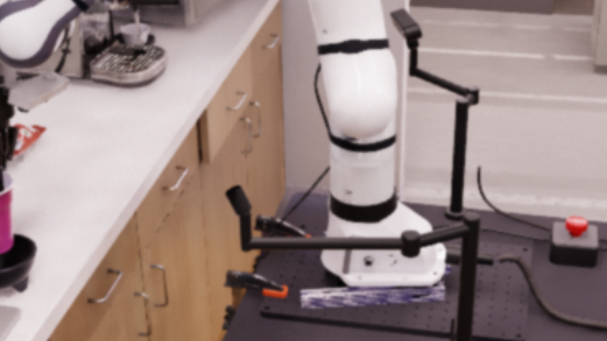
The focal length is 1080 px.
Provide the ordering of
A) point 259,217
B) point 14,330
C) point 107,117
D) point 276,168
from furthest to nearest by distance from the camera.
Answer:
point 276,168
point 107,117
point 259,217
point 14,330

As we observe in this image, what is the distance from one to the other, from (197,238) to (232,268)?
397 mm

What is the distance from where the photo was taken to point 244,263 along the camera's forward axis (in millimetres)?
3187

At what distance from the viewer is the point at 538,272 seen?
196.6 cm

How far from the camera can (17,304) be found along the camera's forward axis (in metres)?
1.778

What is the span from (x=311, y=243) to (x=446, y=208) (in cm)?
72.6

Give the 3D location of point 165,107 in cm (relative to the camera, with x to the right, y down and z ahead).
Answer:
(-30.8, -14.2, 246.5)

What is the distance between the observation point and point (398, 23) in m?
2.099

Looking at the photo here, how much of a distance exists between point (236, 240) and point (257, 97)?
42.9 cm

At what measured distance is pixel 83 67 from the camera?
8.371 feet

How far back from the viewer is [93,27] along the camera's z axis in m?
2.579

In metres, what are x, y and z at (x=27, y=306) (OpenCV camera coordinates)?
(-0.442, 0.219, 1.773)

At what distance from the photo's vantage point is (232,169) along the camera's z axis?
2961 mm

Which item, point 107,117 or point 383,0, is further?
point 383,0

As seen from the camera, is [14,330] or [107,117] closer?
[14,330]

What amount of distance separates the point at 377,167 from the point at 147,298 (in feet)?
2.269

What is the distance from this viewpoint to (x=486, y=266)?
1.963m
